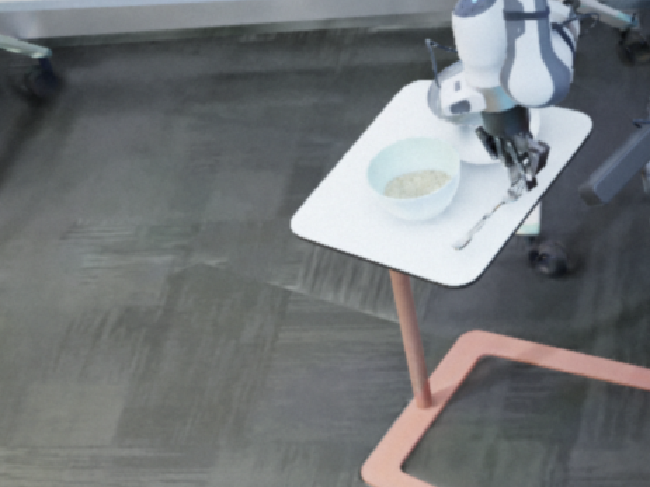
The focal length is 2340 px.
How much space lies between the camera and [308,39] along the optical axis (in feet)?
16.864

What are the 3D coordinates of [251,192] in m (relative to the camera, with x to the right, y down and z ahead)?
(-0.150, -0.104, 4.801)

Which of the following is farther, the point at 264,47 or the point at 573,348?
the point at 264,47

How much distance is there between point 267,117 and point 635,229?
2.997 ft

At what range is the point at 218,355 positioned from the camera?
4469 millimetres

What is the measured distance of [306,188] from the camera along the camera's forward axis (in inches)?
187.80

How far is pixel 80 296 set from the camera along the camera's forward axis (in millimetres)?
4689

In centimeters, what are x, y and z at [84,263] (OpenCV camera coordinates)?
(-48.9, 4.0, 476.2)

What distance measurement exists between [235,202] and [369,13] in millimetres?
621

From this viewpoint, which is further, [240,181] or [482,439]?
[240,181]

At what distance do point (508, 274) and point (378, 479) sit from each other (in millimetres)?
543

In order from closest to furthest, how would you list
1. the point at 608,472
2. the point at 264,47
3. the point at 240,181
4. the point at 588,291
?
the point at 608,472, the point at 588,291, the point at 240,181, the point at 264,47

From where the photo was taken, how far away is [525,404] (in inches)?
164.91

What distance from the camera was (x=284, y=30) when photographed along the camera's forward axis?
518.8cm

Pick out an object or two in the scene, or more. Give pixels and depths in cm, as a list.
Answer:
- silver utensil [510,194]: 360.5 cm
- mint green bowl [437,159]: 370.2 cm

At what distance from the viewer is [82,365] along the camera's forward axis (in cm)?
453.9

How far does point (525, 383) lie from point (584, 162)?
598 millimetres

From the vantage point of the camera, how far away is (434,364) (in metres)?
4.317
